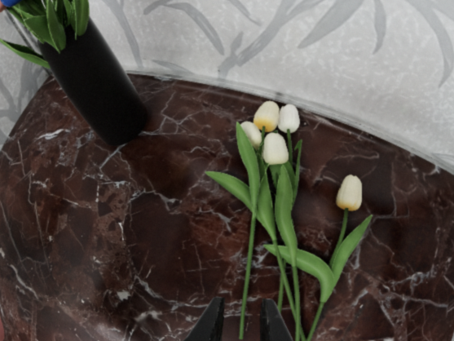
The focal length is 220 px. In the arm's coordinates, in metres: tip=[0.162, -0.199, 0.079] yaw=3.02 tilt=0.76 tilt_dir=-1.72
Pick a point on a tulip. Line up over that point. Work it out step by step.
Tulip: pixel (283, 188)
Spot straight below the gripper: (241, 281)
Error right in the image ≈ 0.045 m
Error up in the image ≈ 0.113 m
Image right, in the arm's axes = (cos(yaw), sin(yaw)) = (cos(3.02), sin(3.02)) = (-0.993, 0.121)
Image up, in the arm's axes = (-sin(yaw), cos(yaw)) = (-0.121, -0.993)
Move = error right * image right + error up * image up = 0.045 * (-0.993, 0.121) + 0.113 * (-0.121, -0.993) = (-0.058, -0.107) m
Goal = tip + move = (0.162, -0.199) + (-0.058, -0.107) = (0.104, -0.306) m
Distance to move = sqrt((-0.058)^2 + (-0.107)^2) = 0.122 m
Lined up before the move (within 0.02 m)? 0.122 >= 0.02, so no
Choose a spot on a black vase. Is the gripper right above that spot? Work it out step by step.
Black vase: pixel (121, 121)
Spot straight below the gripper: (241, 281)
Error right in the image ≈ -0.186 m
Error up in the image ≈ 0.199 m
Image right, in the arm's axes = (cos(yaw), sin(yaw)) = (cos(3.02), sin(3.02)) = (-0.993, 0.121)
Image up, in the arm's axes = (-sin(yaw), cos(yaw)) = (-0.121, -0.993)
Move = error right * image right + error up * image up = -0.186 * (-0.993, 0.121) + 0.199 * (-0.121, -0.993) = (0.161, -0.220) m
Goal = tip + move = (0.162, -0.199) + (0.161, -0.220) = (0.323, -0.419) m
Distance to move = sqrt(0.161^2 + (-0.220)^2) = 0.273 m
Lined up (within 0.02 m)? 0.273 >= 0.02, so no
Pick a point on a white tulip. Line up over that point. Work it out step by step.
White tulip: pixel (291, 121)
Spot straight below the gripper: (241, 281)
Error right in the image ≈ 0.061 m
Error up in the image ≈ 0.218 m
Image right, in the arm's axes = (cos(yaw), sin(yaw)) = (cos(3.02), sin(3.02)) = (-0.993, 0.121)
Image up, in the arm's axes = (-sin(yaw), cos(yaw)) = (-0.121, -0.993)
Move = error right * image right + error up * image up = 0.061 * (-0.993, 0.121) + 0.218 * (-0.121, -0.993) = (-0.087, -0.209) m
Goal = tip + move = (0.162, -0.199) + (-0.087, -0.209) = (0.075, -0.408) m
Distance to move = sqrt((-0.087)^2 + (-0.209)^2) = 0.226 m
Lined up before the move (within 0.02 m)? 0.226 >= 0.02, so no
